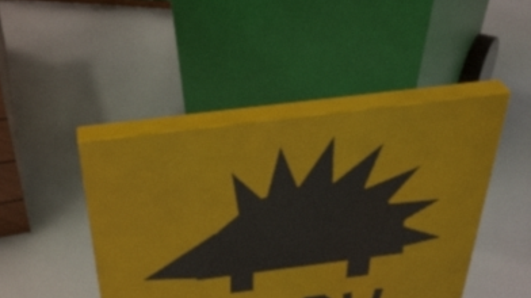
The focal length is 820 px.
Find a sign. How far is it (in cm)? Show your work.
Position in the image: (193, 281)
Edges: (97, 275), (480, 220)
Apparent size = √((480 - 97)² + (275 - 220)²) = 387 px
Actual size ≈ 8.0 cm
Distance = focal length × actual size / apparent size = 820 × 8.0 / 387 = 17.0 cm
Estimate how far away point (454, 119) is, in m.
0.152
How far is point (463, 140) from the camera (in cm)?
15.6
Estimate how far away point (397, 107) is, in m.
0.149
